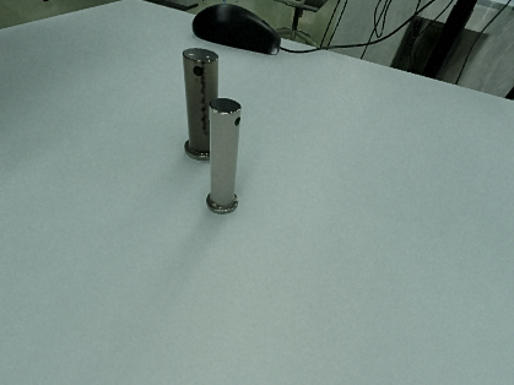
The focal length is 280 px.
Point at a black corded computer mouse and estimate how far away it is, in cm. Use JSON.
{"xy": [227, 22], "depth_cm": 34.0}
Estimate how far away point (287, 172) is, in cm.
20.3
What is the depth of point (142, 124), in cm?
21.3
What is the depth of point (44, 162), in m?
0.169
